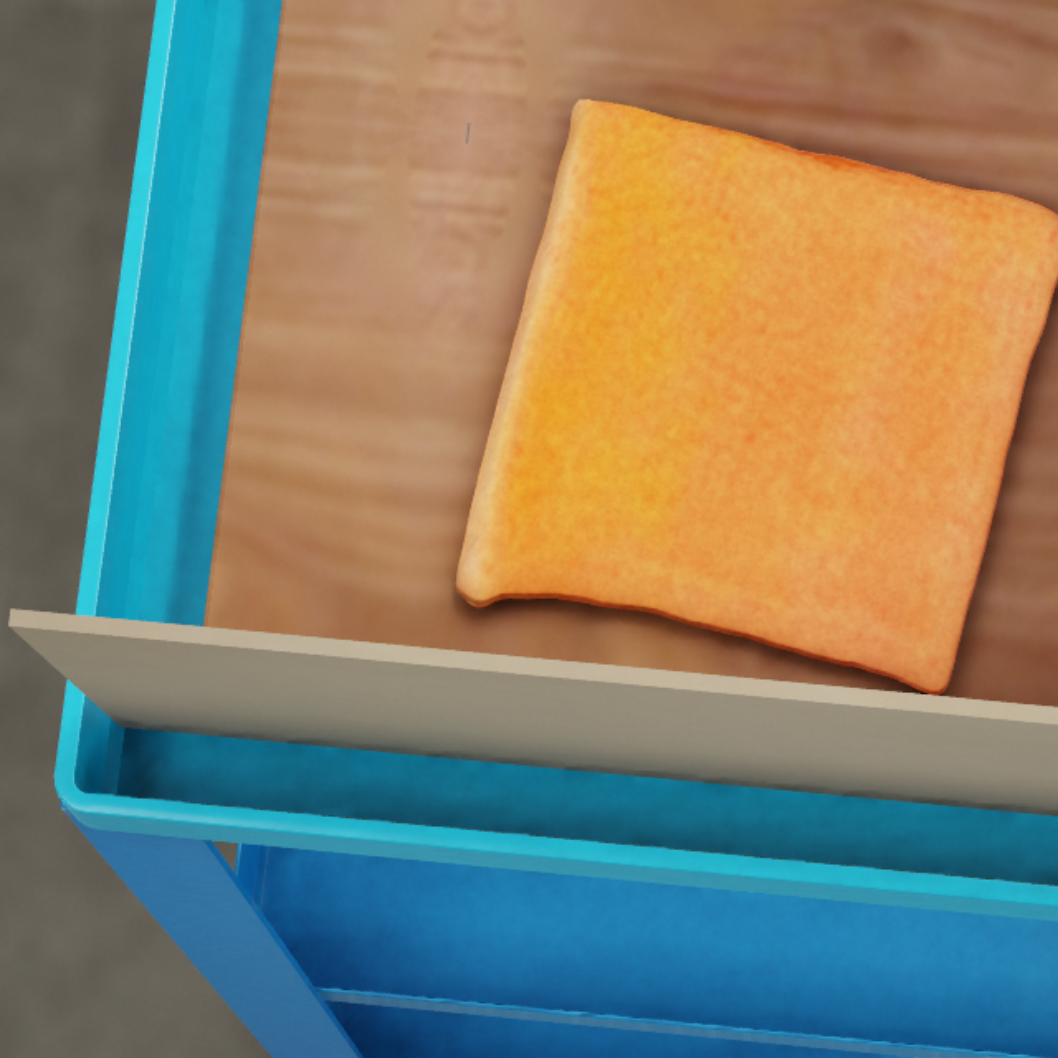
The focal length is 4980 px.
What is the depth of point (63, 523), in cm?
228.9
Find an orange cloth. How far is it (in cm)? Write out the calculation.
Location: (660, 432)
Opposite edges: (512, 347), (1004, 462)
Apparent span = sqrt((1004 - 512)^2 + (462 - 347)^2) = 505 px
Actual span ≈ 14.9 cm
Distance from the camera = focal length * actual span / apparent span = 4980 * 14.9 / 505 = 146.9 cm
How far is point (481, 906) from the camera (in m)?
1.862
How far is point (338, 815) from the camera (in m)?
1.487
